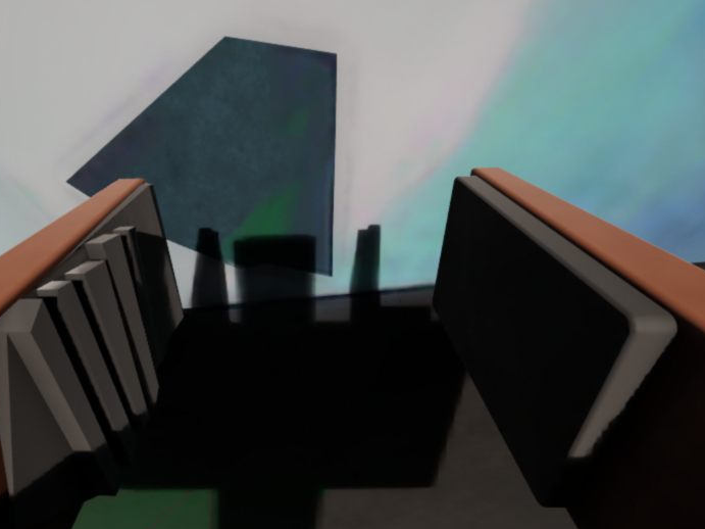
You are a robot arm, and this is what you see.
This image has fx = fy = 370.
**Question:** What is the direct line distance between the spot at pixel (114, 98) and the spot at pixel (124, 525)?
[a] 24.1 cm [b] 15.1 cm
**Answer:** a

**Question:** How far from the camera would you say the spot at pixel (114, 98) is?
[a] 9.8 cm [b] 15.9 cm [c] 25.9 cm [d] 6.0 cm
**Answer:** a

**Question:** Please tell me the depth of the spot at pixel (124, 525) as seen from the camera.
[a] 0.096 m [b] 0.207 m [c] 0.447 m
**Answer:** b

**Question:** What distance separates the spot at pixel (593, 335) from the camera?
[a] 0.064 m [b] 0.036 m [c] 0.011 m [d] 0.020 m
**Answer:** b

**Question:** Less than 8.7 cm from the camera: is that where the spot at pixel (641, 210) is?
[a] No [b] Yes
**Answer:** a

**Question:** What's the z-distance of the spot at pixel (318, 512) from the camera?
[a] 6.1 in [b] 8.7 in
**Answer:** b

